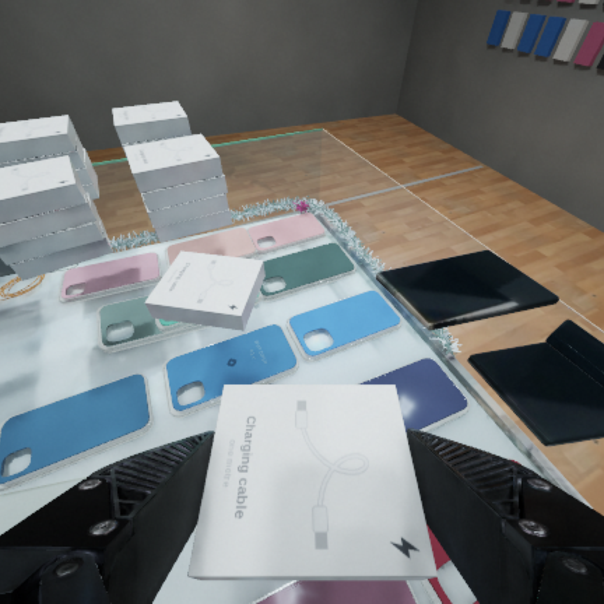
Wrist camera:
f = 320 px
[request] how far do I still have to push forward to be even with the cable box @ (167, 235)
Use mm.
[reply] Roughly 176 mm.
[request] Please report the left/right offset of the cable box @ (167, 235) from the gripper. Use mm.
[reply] Probably 147 mm to the left.
